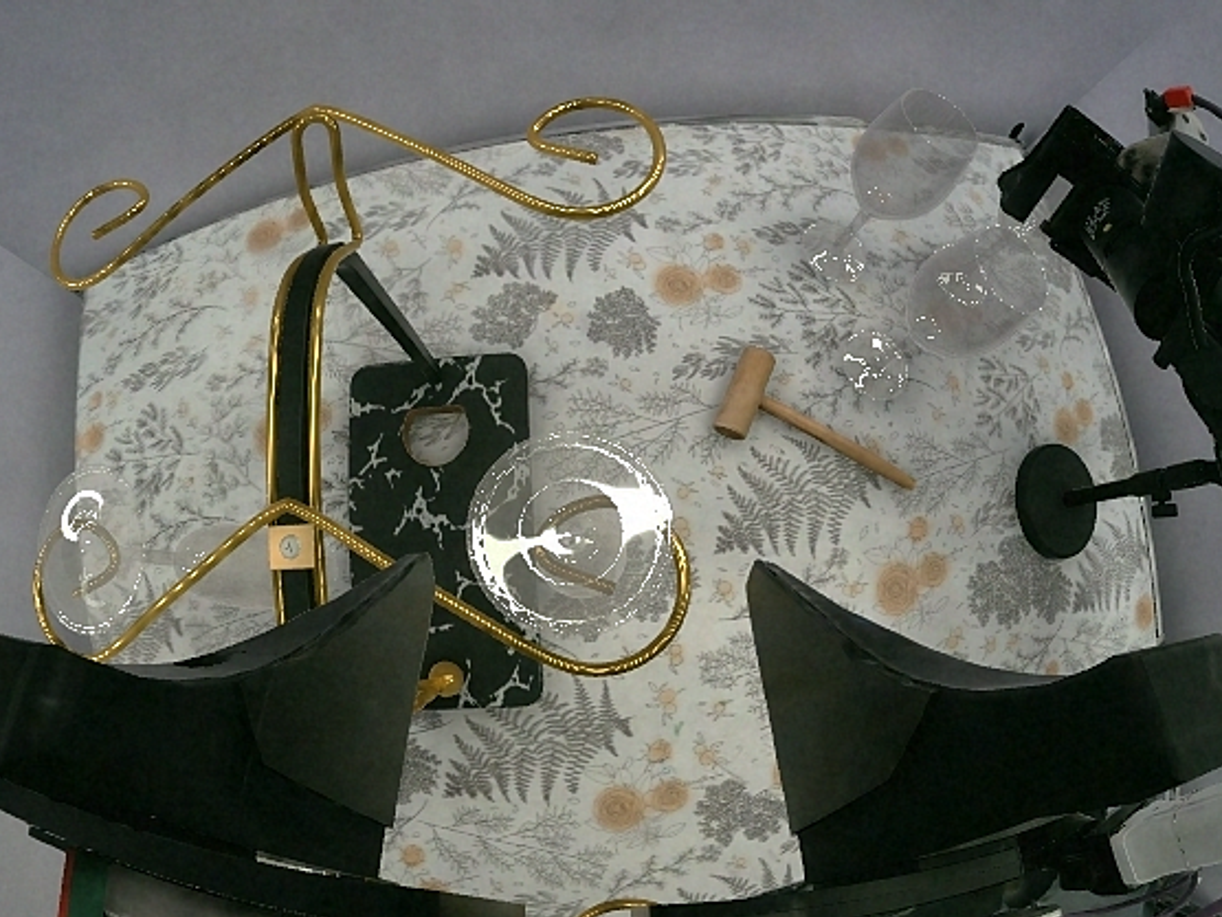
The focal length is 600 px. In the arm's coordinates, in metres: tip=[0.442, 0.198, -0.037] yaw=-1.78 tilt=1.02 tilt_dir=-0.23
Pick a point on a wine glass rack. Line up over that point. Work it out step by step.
Wine glass rack: pixel (506, 652)
Spot straight below the gripper: (586, 558)
Offset right in the picture ≈ -0.050 m
Offset up in the picture ≈ -0.061 m
Picture right, in the arm's axes = (cos(yaw), sin(yaw)) = (cos(-1.78), sin(-1.78)) = (-0.208, -0.978)
Picture up, in the arm's axes = (-sin(yaw), cos(yaw)) = (0.978, -0.208)
Move = offset right · picture right + offset up · picture up = -0.050 · (-0.208, -0.978) + (-0.061) · (0.978, -0.208) = (-0.049, 0.062) m
New position = tip + move = (0.442, 0.198) + (-0.049, 0.062) = (0.393, 0.260) m
Length of the move = √((-0.049)² + 0.062²) = 0.079 m
Lined up already (within 0.02 m)? 0.079 ≥ 0.02, so no
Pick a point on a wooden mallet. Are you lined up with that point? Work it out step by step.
Wooden mallet: pixel (748, 368)
Spot straight below the gripper: (586, 558)
Offset right in the picture ≈ 0.129 m
Offset up in the picture ≈ 0.153 m
Picture right, in the arm's axes = (cos(yaw), sin(yaw)) = (cos(-1.78), sin(-1.78)) = (-0.208, -0.978)
Picture up, in the arm's axes = (-sin(yaw), cos(yaw)) = (0.978, -0.208)
Move = offset right · picture right + offset up · picture up = 0.129 · (-0.208, -0.978) + 0.153 · (0.978, -0.208) = (0.123, -0.158) m
New position = tip + move = (0.442, 0.198) + (0.123, -0.158) = (0.565, 0.040) m
Length of the move = √(0.123² + (-0.158)²) = 0.200 m
Lined up (within 0.02 m)? 0.200 ≥ 0.02, so no
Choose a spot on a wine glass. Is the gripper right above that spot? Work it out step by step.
Wine glass: pixel (928, 148)
Spot straight below the gripper: (586, 558)
Offset right in the picture ≈ 0.214 m
Offset up in the picture ≈ 0.261 m
Picture right, in the arm's axes = (cos(yaw), sin(yaw)) = (cos(-1.78), sin(-1.78)) = (-0.208, -0.978)
Picture up, in the arm's axes = (-sin(yaw), cos(yaw)) = (0.978, -0.208)
Move = offset right · picture right + offset up · picture up = 0.214 · (-0.208, -0.978) + 0.261 · (0.978, -0.208) = (0.211, -0.264) m
New position = tip + move = (0.442, 0.198) + (0.211, -0.264) = (0.653, -0.066) m
Length of the move = √(0.211² + (-0.264)²) = 0.338 m
Lined up (within 0.02 m)? 0.338 ≥ 0.02, so no
